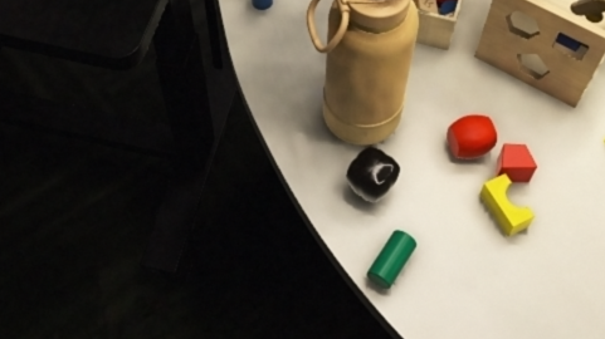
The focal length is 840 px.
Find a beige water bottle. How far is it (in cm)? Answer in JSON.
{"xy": [375, 114], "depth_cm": 94.1}
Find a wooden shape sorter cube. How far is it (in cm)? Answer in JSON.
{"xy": [521, 9], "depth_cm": 95.5}
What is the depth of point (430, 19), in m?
1.03
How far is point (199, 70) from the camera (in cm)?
149.4
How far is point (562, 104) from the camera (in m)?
1.04
